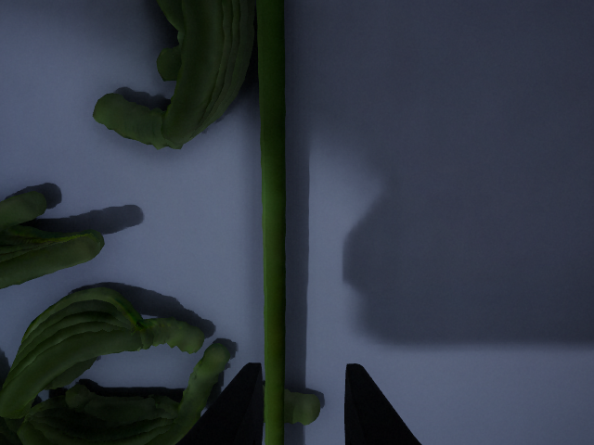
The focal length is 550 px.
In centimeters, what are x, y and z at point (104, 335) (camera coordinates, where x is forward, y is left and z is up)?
(14.3, 5.0, -2.9)

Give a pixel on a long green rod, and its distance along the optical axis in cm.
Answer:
(272, 101), 12.0 cm

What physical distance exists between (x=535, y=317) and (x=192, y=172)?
10.6 centimetres

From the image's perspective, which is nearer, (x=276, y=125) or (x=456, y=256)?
(x=276, y=125)

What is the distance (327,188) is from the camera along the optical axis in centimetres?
14.3

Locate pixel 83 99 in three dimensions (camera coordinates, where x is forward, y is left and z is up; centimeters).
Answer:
(13.3, 5.1, 3.0)

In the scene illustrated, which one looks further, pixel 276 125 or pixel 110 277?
pixel 110 277

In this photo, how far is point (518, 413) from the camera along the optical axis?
0.18m

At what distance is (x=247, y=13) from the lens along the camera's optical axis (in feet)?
0.38

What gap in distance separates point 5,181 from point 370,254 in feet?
0.32

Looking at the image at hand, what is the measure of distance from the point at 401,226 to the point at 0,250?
0.10 metres

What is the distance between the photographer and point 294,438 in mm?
182

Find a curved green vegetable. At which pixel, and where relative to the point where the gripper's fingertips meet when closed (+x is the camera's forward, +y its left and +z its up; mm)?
(215, 46), offset (-10, 17, 67)

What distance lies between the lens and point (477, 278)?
0.507ft

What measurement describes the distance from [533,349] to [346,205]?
0.07m

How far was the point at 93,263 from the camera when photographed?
15.3 centimetres

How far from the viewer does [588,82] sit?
0.13 metres

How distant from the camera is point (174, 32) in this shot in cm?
12.6

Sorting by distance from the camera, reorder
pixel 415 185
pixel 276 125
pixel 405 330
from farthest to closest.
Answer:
pixel 405 330 → pixel 415 185 → pixel 276 125
